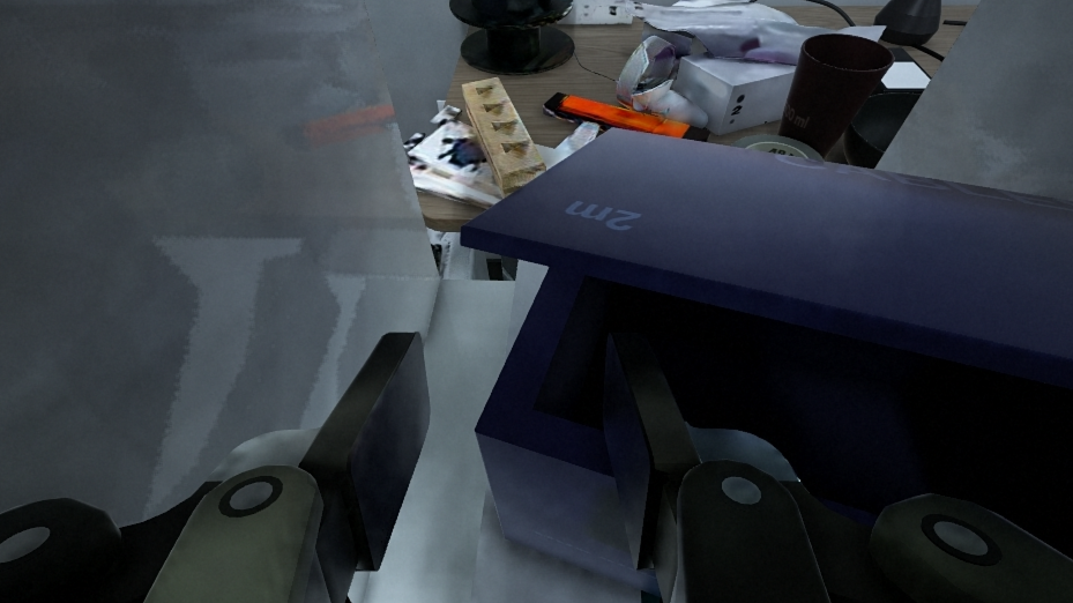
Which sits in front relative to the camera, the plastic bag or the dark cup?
dark cup
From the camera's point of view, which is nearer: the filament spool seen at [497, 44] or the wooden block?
wooden block
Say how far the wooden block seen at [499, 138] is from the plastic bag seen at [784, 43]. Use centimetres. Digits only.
41.9
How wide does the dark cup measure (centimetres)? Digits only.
8.4
